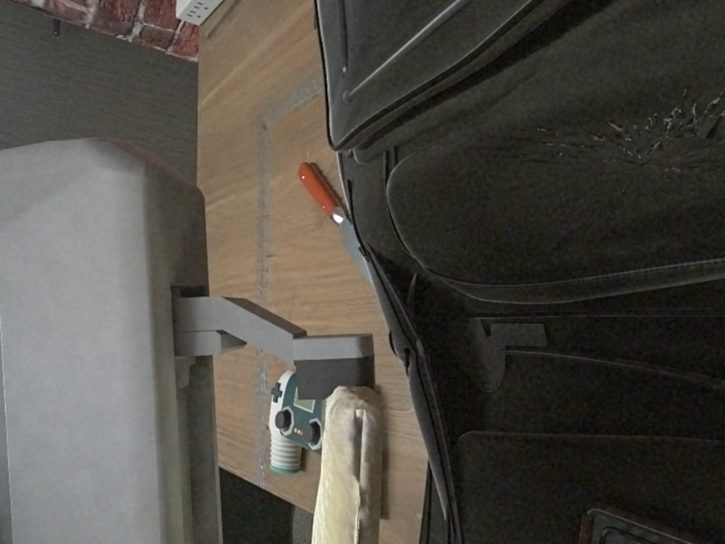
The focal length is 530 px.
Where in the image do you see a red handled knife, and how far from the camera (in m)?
(338,215), 0.508 m

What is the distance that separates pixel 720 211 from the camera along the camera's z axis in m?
0.154

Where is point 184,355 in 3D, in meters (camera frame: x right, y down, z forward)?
(-0.042, 0.020, 0.124)

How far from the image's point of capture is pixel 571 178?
0.593 ft

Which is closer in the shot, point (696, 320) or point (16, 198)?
point (16, 198)

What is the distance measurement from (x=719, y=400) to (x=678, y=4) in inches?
4.34

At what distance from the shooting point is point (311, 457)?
0.533 m

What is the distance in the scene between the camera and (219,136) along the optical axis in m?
0.783

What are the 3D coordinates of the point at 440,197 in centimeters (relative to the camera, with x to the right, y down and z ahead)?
(3.0, -2.8, 21.3)

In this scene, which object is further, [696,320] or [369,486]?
[696,320]

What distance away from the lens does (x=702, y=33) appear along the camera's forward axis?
0.142 metres

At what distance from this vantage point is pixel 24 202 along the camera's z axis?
0.120 meters

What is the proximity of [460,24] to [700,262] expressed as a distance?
0.111 meters

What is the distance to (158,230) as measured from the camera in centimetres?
12.2

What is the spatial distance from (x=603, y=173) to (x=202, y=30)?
0.835 meters

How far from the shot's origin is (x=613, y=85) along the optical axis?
0.163 m

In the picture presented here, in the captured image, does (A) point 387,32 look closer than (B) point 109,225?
No

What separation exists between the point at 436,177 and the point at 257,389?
0.488 m
